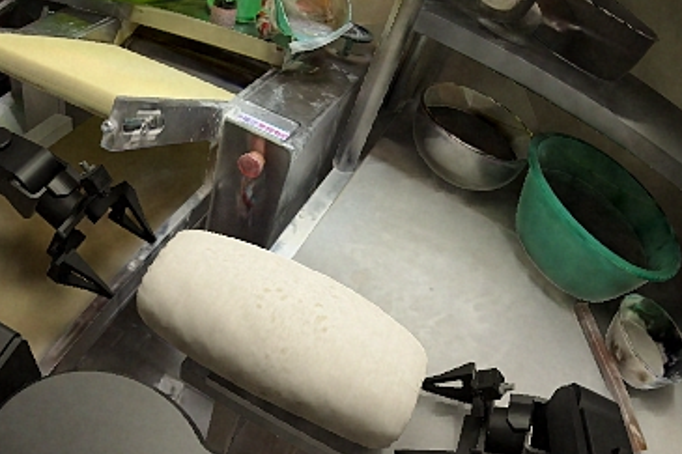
Looking at the picture, what's the actual width of the large white dough roll @ (206, 284) in cm? Use a full sentence.
For the large white dough roll @ (206, 284), the width is 15.5 cm.
Figure out the length of the large white dough roll @ (206, 284). Give it in cm. Use a full sentence.
The estimate for the length of the large white dough roll @ (206, 284) is 32.1 cm.
Of the crumpled plastic bag @ (312, 15) and the metal shelf rack @ (451, 6), which is a longer way from the camera? Use a full sentence.
Looking at the crumpled plastic bag @ (312, 15) and the metal shelf rack @ (451, 6), the one further back is the crumpled plastic bag.
